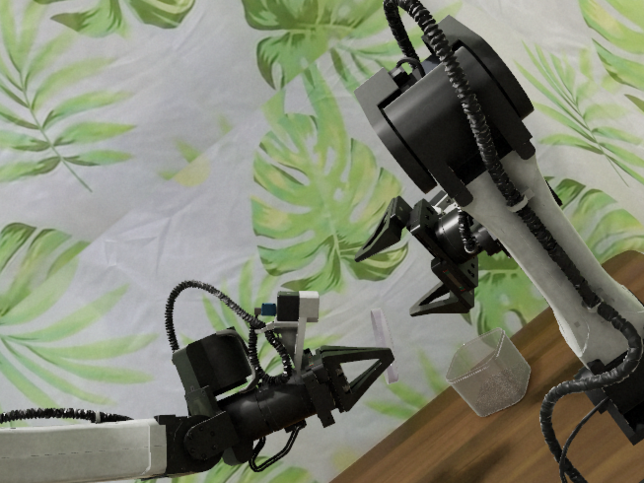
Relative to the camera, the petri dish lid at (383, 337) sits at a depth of 84 cm.
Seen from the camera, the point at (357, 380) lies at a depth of 85 cm.
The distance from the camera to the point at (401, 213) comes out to 81 cm.
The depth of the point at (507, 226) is 50 cm.
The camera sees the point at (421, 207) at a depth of 81 cm.
